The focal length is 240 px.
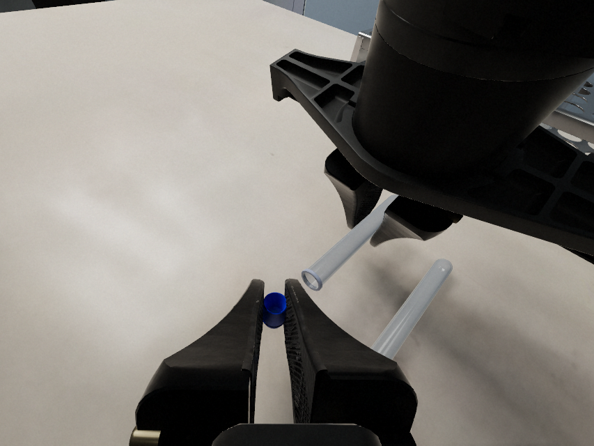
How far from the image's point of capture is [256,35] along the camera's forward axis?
467 mm

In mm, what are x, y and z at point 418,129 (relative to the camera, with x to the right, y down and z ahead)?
(35, -28, 74)

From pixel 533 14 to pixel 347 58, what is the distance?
0.503m

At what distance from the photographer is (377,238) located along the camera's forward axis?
0.154 metres

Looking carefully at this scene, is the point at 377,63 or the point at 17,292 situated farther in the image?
the point at 17,292

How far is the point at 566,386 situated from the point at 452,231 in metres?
0.121

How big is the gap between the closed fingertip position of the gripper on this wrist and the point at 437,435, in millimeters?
121

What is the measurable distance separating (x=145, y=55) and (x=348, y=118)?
0.427 metres

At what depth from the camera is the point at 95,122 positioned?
9.69 inches

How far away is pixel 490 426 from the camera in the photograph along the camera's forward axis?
0.149 metres

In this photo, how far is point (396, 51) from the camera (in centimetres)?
6.5

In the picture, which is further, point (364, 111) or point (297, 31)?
point (297, 31)

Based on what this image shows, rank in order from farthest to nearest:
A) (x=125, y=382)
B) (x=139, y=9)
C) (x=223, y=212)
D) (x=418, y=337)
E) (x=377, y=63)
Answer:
(x=139, y=9) > (x=223, y=212) > (x=418, y=337) > (x=125, y=382) > (x=377, y=63)

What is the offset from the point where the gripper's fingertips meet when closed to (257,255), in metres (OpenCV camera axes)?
(-0.020, -0.012, 0.064)

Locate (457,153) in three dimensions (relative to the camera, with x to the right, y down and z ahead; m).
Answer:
(0.047, -0.021, 0.076)

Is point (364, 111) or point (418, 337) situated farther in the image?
point (418, 337)

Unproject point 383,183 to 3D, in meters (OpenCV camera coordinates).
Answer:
(0.031, -0.015, 0.092)

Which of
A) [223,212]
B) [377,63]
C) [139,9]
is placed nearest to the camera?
[377,63]

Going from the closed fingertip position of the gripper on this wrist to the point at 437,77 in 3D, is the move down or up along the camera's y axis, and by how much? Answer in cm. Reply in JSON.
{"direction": "up", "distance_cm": 7.3}

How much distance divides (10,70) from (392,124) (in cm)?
48.6

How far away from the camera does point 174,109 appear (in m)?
0.283

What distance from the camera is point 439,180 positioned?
0.283ft

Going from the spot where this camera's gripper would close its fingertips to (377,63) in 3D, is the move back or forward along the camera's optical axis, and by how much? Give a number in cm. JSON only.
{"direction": "back", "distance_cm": 5.0}

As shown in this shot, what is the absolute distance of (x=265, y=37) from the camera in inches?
18.46

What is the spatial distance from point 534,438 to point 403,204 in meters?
0.163

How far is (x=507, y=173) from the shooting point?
8.7cm

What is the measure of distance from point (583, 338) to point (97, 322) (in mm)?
336
